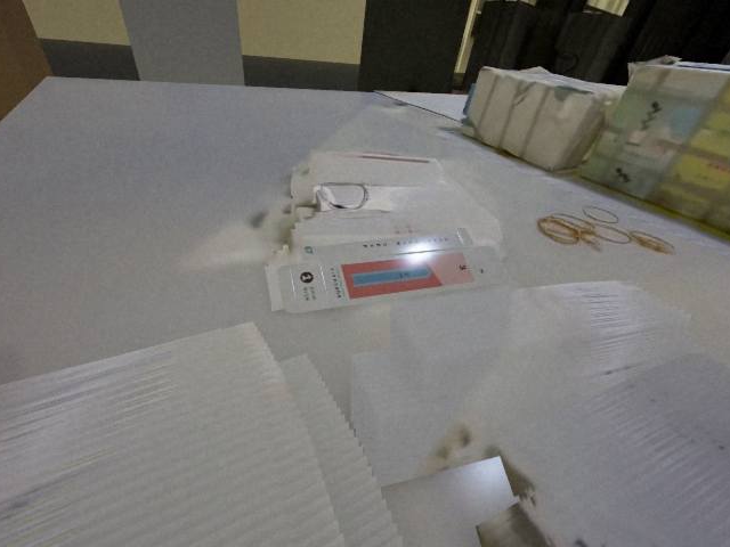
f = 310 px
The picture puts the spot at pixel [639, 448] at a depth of 16.0cm.
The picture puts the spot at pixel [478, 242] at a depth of 35.6cm.
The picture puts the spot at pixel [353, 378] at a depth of 18.4cm.
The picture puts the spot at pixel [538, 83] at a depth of 68.8cm.
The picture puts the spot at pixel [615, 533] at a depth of 13.2cm.
